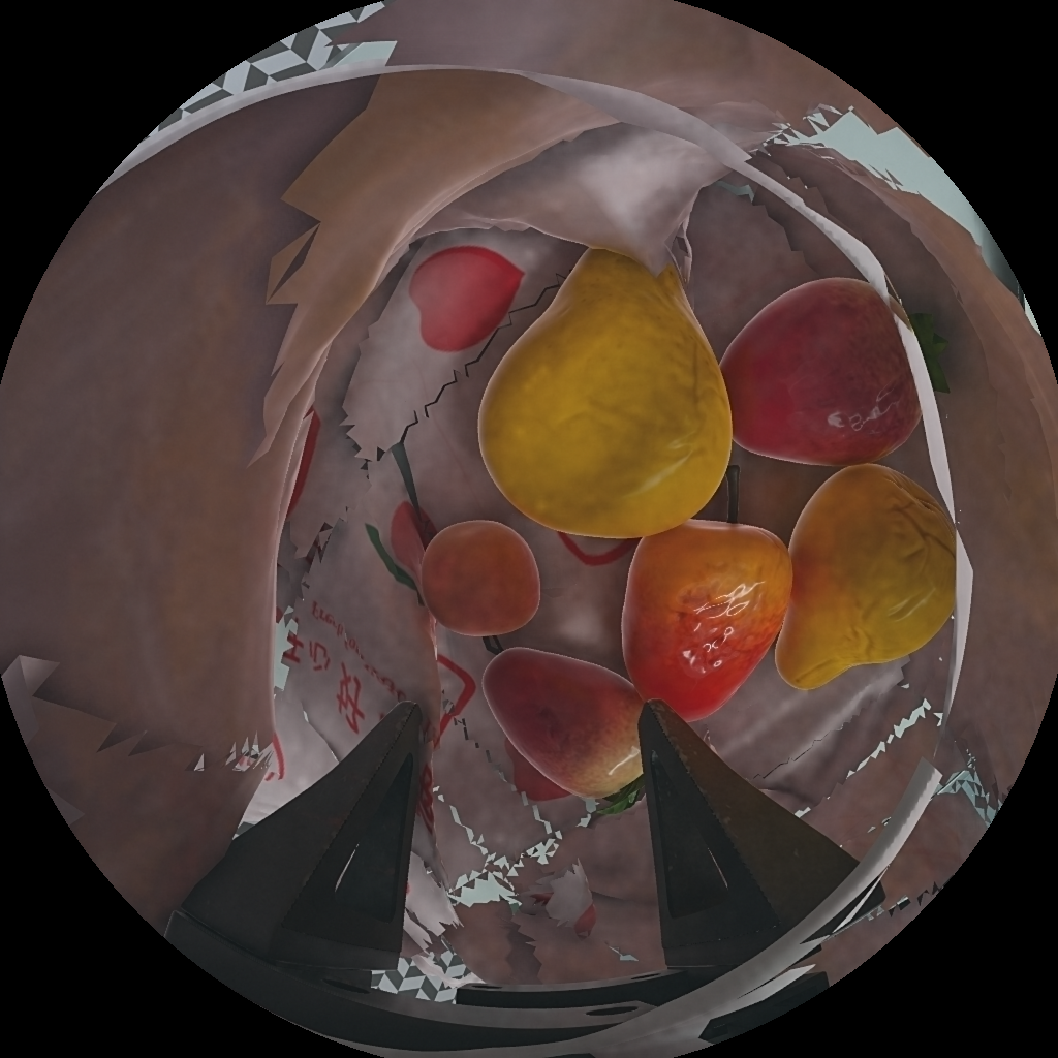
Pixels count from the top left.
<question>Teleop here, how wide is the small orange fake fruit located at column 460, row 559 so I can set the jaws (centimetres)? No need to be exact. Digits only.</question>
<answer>4</answer>
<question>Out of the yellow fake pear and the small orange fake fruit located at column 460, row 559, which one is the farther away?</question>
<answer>small orange fake fruit</answer>
